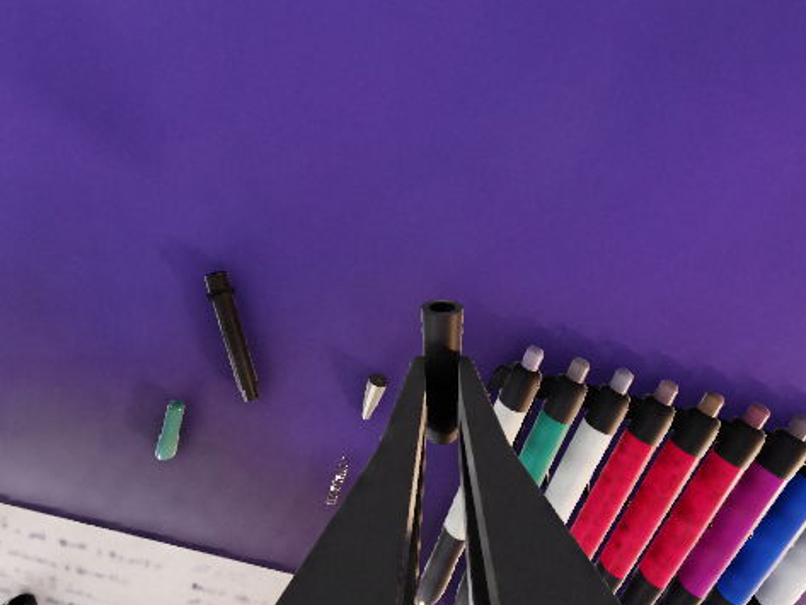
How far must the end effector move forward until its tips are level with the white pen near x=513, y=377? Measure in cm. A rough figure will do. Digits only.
2

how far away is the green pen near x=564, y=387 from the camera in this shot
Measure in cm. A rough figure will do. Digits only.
15

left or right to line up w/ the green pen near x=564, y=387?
right

